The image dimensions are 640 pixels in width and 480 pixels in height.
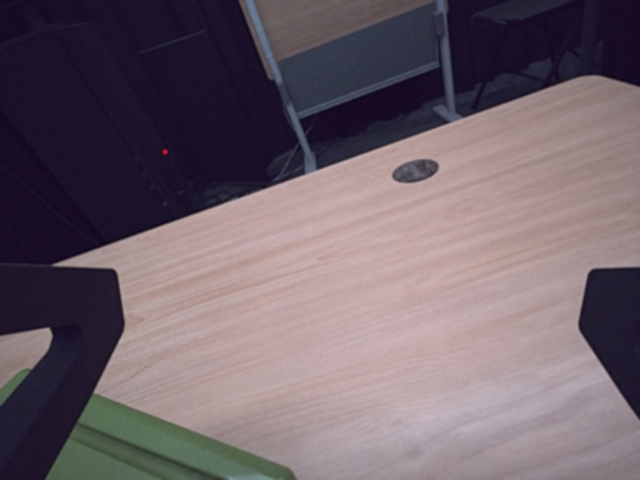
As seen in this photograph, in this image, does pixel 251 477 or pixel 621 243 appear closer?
pixel 251 477

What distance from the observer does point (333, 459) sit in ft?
0.700

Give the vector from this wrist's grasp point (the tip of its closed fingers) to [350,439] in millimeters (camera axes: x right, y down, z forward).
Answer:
(10, 97, 133)

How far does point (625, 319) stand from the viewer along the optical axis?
0.074 meters

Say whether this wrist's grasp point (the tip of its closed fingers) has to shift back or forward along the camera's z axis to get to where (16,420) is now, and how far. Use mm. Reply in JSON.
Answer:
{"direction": "back", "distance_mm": 25}

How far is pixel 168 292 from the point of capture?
15.47 inches

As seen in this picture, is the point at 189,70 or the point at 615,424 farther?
the point at 189,70

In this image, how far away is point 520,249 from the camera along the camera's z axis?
29.0 cm

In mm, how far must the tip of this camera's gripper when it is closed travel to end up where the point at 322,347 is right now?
201

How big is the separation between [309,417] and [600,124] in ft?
1.263

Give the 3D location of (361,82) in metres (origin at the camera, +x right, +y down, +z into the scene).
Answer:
(0.192, -0.727, 1.834)

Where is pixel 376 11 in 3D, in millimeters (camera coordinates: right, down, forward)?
(243, -980, 1700)

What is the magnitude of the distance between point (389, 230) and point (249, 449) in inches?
8.24

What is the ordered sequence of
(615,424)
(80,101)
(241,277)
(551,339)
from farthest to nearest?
(80,101), (241,277), (551,339), (615,424)

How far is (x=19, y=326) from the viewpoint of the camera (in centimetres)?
5.7

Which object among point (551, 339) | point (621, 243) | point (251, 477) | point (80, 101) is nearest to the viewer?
point (251, 477)

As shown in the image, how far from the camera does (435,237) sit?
1.086ft

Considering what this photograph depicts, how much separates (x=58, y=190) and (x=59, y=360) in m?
1.877

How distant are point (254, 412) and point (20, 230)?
1.733 metres

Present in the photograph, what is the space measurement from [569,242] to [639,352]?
0.242 metres

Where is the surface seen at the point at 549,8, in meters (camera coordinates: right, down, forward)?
(0.787, -0.796, 1.362)

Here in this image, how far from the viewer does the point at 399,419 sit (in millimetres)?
219

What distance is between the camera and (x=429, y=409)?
0.218 metres

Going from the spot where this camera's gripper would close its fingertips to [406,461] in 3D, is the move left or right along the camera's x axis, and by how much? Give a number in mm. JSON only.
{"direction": "right", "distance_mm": 37}

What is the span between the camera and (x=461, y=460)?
193mm

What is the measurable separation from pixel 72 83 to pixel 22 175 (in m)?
0.405
